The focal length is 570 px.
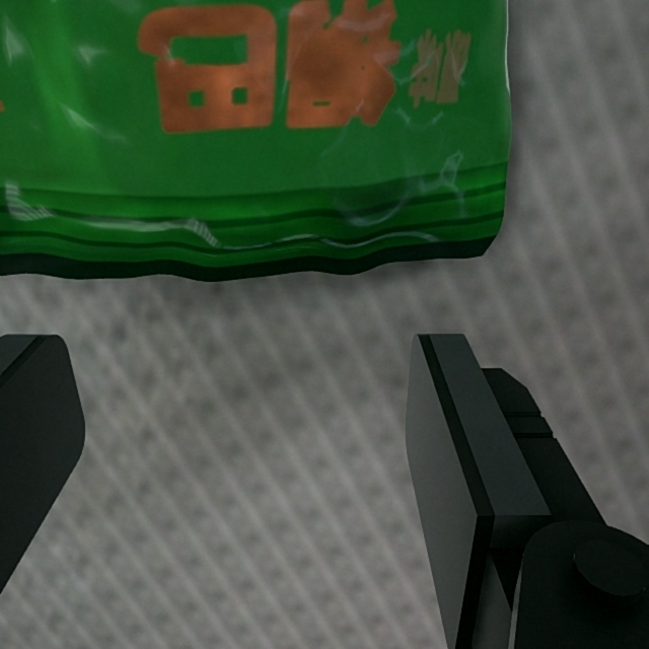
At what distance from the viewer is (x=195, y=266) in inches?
3.44

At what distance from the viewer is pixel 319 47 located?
0.257ft

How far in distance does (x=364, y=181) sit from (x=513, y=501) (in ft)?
0.185

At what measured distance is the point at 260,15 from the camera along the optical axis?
0.073 metres

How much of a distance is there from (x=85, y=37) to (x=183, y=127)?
16 mm

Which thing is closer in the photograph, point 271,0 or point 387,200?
point 271,0

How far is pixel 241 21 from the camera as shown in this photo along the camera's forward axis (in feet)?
0.240

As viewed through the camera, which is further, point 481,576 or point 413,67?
point 413,67

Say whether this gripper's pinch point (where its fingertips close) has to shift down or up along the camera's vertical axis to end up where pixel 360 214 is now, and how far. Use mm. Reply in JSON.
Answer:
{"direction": "up", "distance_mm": 29}

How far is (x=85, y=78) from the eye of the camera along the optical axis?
0.259 ft

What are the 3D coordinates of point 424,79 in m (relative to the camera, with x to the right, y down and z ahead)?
(0.015, -0.037, 0.087)

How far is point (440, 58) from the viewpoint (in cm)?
8.6

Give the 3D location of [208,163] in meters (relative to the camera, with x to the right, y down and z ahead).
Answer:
(-0.017, -0.024, 0.085)

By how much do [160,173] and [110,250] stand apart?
0.050 ft

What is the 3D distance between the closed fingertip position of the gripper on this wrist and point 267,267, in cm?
2.1

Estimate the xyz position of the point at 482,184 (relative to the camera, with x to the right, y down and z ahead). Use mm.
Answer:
(28, -25, 100)

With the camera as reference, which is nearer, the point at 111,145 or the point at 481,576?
the point at 481,576

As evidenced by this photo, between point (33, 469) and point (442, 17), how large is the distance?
0.085m

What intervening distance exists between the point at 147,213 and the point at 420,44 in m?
0.048

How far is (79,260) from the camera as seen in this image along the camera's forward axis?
3.53 inches

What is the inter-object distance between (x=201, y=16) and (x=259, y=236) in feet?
0.105

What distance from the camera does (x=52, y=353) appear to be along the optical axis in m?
0.081

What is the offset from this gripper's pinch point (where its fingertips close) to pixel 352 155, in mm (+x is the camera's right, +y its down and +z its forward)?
(17, -37, 3)

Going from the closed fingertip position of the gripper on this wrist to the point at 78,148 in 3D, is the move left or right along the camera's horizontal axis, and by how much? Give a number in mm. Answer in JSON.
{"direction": "left", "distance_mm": 24}

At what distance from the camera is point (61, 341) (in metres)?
0.084
